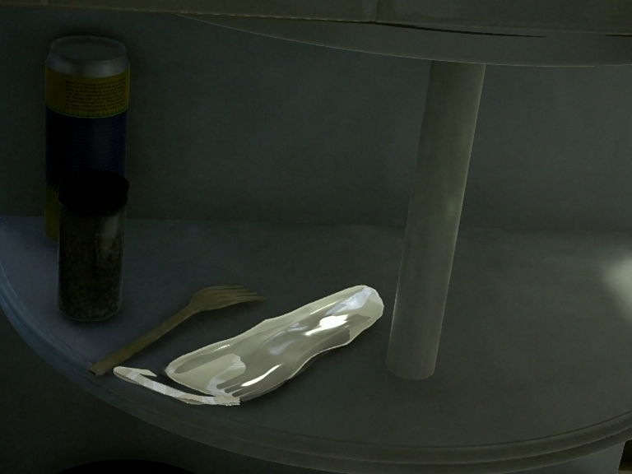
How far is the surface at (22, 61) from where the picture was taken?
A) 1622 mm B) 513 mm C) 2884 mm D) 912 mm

D) 912 mm

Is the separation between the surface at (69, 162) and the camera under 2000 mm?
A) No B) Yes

B) Yes

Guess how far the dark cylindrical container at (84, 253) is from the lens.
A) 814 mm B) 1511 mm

A) 814 mm

